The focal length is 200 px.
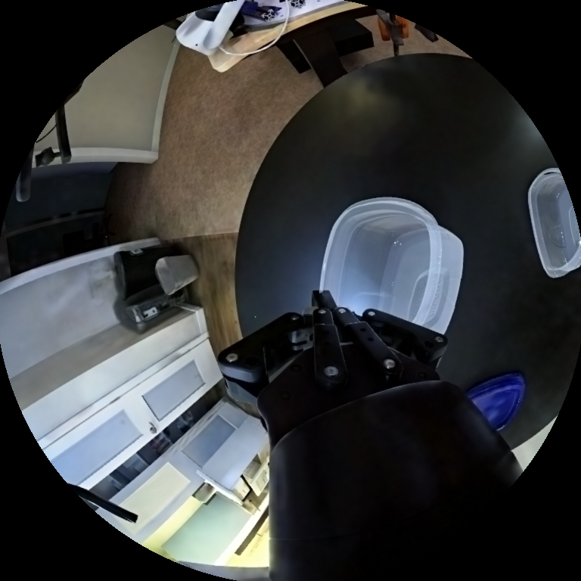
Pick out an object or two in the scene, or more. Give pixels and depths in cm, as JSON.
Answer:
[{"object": "small grey bin", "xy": [177, 268], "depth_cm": 137.4}]

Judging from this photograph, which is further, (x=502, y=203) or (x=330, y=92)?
(x=330, y=92)

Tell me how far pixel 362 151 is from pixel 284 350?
0.290m

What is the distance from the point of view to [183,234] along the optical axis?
1534 mm

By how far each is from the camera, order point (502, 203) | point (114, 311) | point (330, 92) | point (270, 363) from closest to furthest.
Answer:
point (270, 363) → point (502, 203) → point (330, 92) → point (114, 311)

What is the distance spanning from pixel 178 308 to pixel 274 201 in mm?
1742

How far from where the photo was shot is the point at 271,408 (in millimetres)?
65

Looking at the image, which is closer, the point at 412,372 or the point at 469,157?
the point at 412,372

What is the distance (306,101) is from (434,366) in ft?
4.491

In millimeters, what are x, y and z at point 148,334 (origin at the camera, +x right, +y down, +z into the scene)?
(-1039, 324, 1216)

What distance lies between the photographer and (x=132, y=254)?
125.8 cm

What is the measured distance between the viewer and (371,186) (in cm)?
25.2

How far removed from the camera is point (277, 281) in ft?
1.206

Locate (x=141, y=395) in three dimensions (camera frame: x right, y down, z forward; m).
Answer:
(-1.106, 0.779, 1.088)

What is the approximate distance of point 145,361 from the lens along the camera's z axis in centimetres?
115.7

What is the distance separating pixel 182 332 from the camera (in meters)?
1.489

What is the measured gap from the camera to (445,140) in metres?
0.176

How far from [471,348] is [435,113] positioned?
0.387m
